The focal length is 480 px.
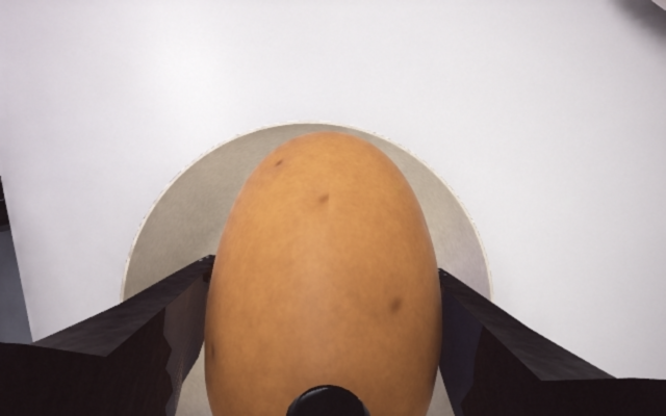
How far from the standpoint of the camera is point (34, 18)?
0.246 meters

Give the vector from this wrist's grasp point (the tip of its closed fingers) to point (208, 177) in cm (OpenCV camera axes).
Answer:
(-5.0, -3.4, 6.1)

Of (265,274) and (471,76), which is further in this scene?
(471,76)

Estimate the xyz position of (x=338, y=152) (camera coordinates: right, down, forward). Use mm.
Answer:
(1, -14, 122)

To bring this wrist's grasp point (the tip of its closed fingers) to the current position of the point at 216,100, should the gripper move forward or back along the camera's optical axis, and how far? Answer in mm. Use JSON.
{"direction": "forward", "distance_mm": 109}

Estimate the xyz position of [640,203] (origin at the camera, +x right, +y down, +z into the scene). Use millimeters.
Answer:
(165, -3, 257)

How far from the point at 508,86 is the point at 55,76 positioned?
23.6 centimetres

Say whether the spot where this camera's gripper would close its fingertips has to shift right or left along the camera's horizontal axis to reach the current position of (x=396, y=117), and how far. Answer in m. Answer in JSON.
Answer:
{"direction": "right", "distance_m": 0.036}

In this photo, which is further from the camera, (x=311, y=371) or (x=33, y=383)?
(x=311, y=371)

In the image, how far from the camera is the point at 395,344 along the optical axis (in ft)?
0.333

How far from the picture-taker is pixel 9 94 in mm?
242

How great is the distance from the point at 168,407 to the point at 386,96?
0.626ft

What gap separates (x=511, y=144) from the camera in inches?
10.06

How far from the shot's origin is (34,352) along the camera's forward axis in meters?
0.064

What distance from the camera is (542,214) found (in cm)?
25.3

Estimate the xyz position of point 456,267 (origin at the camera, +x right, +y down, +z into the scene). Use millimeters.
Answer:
(54, 26, 210)

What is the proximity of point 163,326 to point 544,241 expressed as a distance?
21.1 cm

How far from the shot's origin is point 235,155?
199 millimetres

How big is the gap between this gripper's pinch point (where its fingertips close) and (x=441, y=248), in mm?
93

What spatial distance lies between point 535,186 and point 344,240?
183 mm

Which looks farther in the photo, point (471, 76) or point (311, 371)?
point (471, 76)

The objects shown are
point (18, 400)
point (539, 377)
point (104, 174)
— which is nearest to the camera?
point (18, 400)

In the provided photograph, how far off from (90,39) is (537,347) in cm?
25.2

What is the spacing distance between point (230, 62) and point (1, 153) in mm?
122

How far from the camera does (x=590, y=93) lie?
10.27 inches

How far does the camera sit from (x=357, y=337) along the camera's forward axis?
0.098m

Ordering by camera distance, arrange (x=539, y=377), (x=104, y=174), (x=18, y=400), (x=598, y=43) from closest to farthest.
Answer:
(x=18, y=400) → (x=539, y=377) → (x=104, y=174) → (x=598, y=43)
